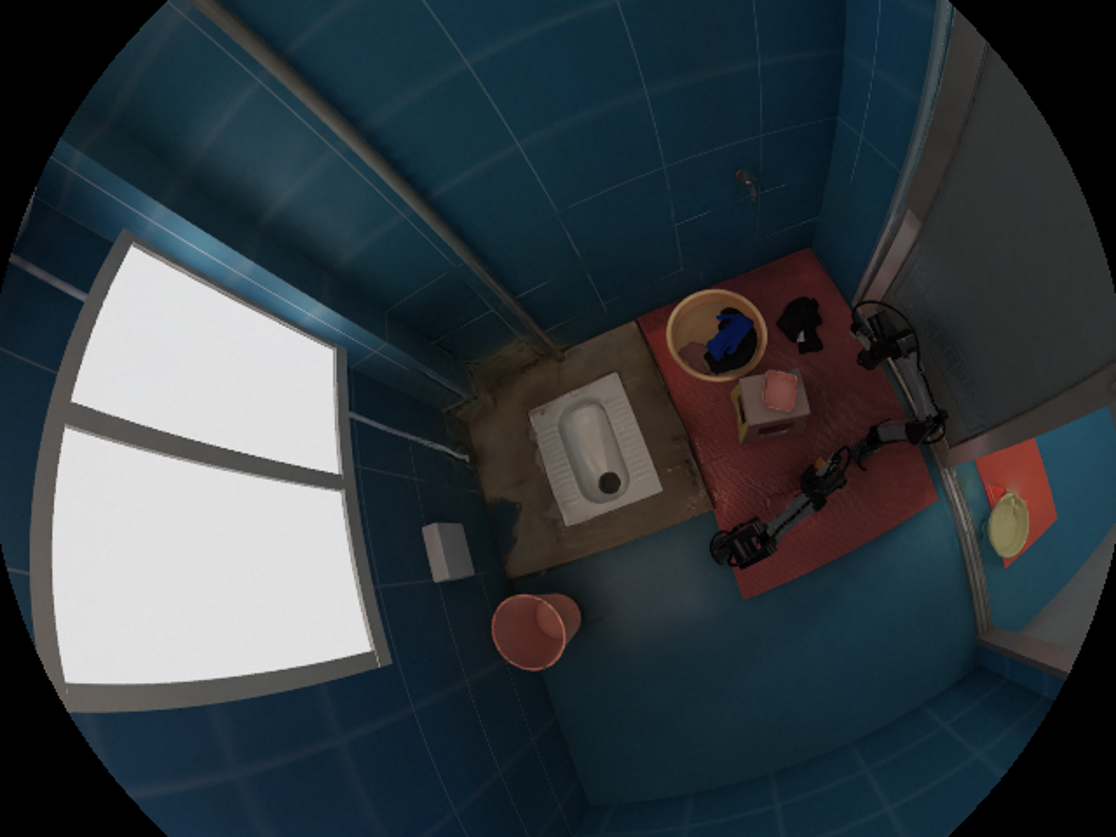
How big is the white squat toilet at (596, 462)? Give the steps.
Physical size ≈ 47.9 cm
Endpoints: (571, 394), (614, 508)
Size in the image = √((614 − 571)² + (508 − 394)²) = 122 px
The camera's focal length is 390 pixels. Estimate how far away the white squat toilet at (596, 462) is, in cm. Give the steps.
Distance = focal length × physical size ÷ size in the image = 390 × 47.9 ÷ 122 = 153.1 cm
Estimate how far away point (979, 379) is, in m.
0.661
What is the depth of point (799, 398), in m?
1.078
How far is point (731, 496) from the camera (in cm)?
127.5
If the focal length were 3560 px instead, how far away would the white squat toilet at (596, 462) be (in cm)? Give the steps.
Distance = focal length × physical size ÷ size in the image = 3560 × 47.9 ÷ 122 = 1397.7 cm
